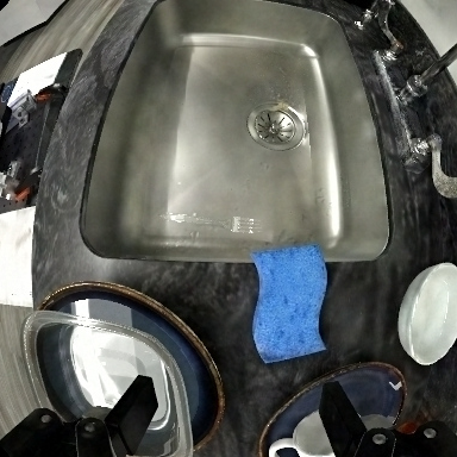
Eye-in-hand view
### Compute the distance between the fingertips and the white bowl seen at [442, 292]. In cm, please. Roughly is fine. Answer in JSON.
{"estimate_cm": 33}

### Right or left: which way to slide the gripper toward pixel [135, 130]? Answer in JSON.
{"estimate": "left"}

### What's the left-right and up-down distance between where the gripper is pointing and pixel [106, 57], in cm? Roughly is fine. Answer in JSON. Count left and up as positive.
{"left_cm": 22, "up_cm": 36}

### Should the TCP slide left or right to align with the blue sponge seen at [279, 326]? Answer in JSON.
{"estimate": "right"}

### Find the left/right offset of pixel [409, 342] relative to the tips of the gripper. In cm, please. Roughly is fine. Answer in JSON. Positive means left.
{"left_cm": -19}

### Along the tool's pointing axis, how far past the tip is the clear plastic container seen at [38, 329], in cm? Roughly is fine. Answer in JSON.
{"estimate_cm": 3}

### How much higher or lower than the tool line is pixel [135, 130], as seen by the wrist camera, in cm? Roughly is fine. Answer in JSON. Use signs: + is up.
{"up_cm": 27}

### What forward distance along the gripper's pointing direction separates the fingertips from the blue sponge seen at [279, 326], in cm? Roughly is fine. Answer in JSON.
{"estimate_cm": 11}

